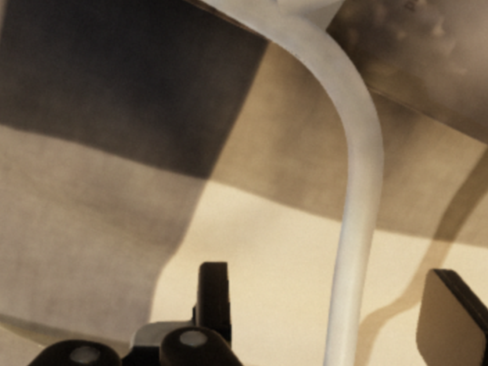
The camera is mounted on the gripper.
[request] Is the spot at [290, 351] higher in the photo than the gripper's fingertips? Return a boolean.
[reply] false
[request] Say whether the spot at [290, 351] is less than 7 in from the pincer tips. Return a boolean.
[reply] true
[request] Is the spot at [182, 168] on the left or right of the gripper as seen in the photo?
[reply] left
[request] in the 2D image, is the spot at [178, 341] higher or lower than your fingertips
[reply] lower
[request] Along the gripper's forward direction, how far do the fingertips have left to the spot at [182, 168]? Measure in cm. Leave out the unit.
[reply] 3.0
